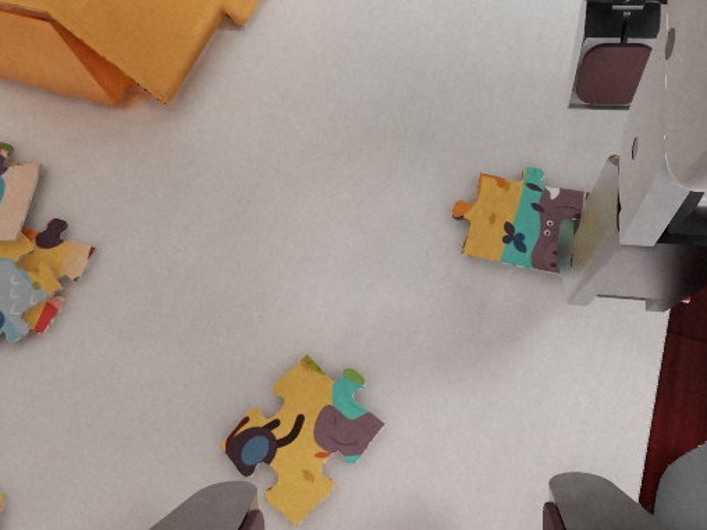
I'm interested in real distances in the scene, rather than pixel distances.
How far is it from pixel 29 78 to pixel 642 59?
35.6 cm

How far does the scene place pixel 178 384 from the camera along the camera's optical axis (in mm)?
271

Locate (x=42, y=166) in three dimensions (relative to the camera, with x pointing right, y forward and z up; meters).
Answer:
(-0.180, 0.340, 0.057)

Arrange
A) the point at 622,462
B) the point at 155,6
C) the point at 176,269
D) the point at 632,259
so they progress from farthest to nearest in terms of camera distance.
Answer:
the point at 155,6
the point at 176,269
the point at 622,462
the point at 632,259

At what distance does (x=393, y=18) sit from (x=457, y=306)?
207 millimetres

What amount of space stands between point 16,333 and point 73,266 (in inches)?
1.67

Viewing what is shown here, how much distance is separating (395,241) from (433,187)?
0.040 meters

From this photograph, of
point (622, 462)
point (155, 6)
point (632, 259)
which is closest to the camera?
point (632, 259)

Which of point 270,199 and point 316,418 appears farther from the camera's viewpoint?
point 270,199

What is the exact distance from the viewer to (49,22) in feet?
0.991

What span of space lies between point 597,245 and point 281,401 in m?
0.170

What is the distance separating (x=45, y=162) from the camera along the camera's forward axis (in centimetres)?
34.6

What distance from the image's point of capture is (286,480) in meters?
0.240

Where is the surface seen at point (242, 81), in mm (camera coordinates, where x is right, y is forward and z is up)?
(-68, 353, 115)

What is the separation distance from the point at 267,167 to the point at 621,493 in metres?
0.247

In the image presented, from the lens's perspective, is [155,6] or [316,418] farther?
[155,6]

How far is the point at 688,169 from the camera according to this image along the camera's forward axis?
0.241 ft

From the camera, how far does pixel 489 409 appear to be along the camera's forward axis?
24.2 cm

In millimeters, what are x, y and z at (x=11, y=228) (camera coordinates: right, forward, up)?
(-185, 318, 19)

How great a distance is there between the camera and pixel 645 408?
23.0cm

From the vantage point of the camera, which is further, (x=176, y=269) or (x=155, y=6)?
(x=155, y=6)

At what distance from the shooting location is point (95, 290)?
0.302 m

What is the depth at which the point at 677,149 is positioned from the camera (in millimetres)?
79
